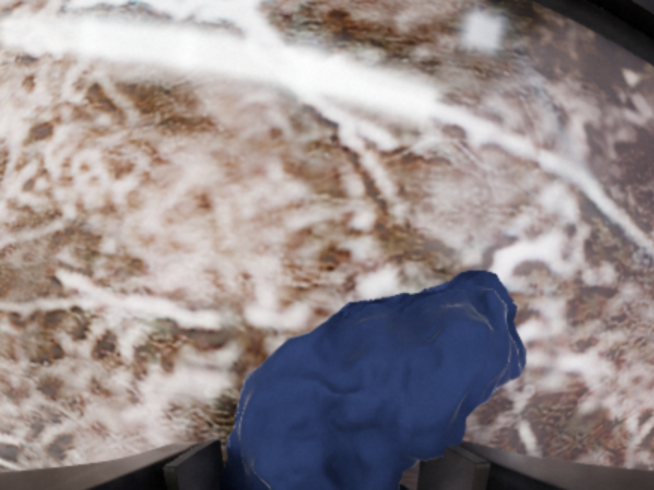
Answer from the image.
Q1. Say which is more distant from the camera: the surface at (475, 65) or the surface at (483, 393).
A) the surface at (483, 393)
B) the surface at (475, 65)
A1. B

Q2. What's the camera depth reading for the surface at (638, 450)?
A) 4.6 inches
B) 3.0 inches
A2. A

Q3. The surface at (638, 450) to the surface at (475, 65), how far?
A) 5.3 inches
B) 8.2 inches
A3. A

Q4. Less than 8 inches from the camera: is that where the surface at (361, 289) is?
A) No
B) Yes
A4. B

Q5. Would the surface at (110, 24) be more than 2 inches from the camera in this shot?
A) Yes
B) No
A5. A

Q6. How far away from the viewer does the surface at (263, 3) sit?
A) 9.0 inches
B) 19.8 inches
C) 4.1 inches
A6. C

